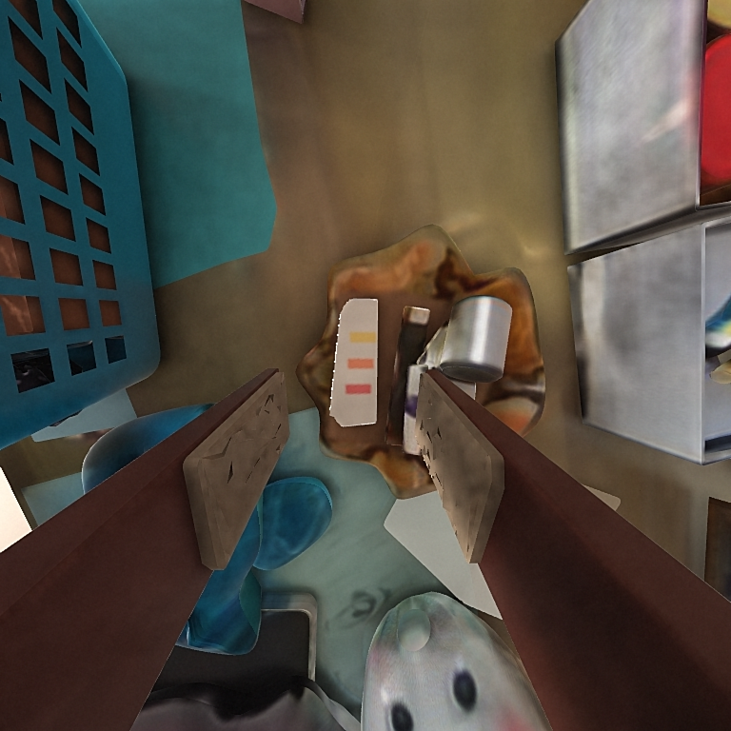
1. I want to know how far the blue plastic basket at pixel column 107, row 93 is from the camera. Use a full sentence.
As far as I can tell, the blue plastic basket at pixel column 107, row 93 is 10.7cm from the camera.
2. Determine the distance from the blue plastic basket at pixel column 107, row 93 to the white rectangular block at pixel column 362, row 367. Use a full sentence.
Going straight from the blue plastic basket at pixel column 107, row 93 to the white rectangular block at pixel column 362, row 367 covers 18.1cm.
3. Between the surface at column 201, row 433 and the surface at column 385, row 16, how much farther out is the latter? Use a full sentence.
Along the optical axis, the surface at column 385, row 16 is offset behind the surface at column 201, row 433 by 9.7cm.
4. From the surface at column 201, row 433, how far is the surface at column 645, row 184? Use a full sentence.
The segment joining the surface at column 201, row 433 and the surface at column 645, row 184 has a length of 21.4cm.
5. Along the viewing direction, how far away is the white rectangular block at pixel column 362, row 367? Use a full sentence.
The white rectangular block at pixel column 362, row 367 appears at a camera distance of 13.5cm.
